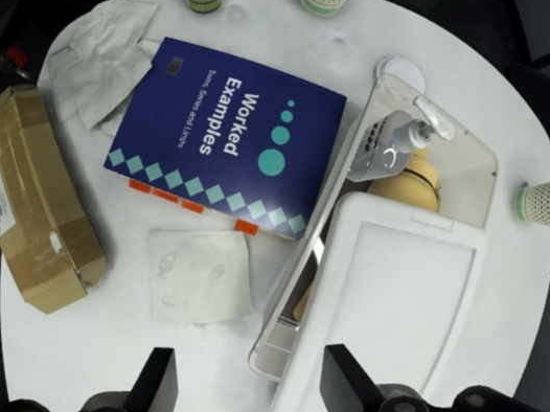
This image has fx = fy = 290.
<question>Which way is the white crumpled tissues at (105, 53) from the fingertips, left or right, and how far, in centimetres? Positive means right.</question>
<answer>-18.6</answer>
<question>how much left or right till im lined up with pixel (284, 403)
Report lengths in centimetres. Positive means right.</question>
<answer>4.3</answer>
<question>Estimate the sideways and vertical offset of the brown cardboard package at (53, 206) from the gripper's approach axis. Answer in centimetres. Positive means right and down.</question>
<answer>-21.7, -5.1</answer>
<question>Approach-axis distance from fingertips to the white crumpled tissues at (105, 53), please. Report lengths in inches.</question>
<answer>10.1</answer>
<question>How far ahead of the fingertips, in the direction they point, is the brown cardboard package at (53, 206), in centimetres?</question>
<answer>20.7</answer>
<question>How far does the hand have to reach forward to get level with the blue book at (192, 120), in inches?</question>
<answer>8.9</answer>
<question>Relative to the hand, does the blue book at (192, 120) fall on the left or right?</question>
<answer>left</answer>
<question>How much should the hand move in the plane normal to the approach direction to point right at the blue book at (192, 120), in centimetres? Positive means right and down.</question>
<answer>-5.1, -14.8</answer>
